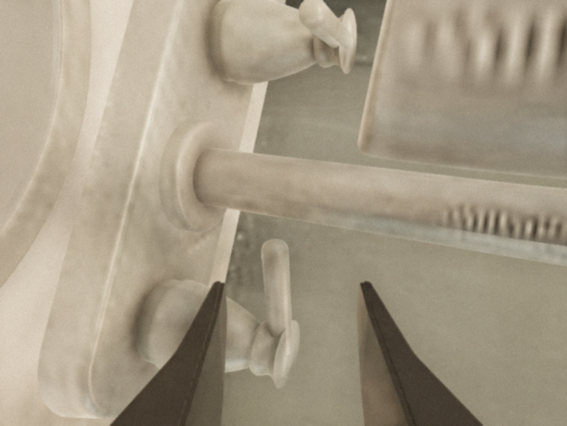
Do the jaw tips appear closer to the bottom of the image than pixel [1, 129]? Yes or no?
Yes.
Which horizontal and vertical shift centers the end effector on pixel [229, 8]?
Left by 0.8 inches, then up by 2.7 inches.
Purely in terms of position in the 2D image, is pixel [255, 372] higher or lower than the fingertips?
Lower.
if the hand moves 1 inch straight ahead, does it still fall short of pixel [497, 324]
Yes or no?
Yes.
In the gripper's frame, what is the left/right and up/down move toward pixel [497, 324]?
Right by 3.1 inches, then down by 1.5 inches.
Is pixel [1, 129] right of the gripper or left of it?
Left.
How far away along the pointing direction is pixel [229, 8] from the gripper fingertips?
2.3 inches.
